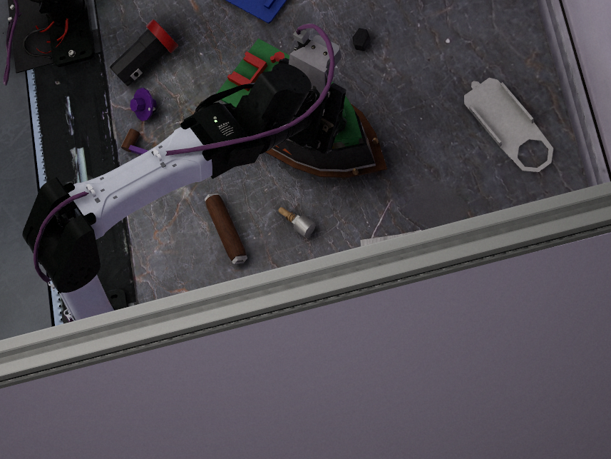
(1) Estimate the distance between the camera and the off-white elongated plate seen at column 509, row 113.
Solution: About 7.1 feet.
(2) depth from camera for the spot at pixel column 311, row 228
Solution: About 7.1 feet.
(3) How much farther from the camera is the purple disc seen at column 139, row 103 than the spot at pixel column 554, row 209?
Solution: About 3.9 feet.
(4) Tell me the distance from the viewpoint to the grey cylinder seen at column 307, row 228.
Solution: About 7.1 feet.
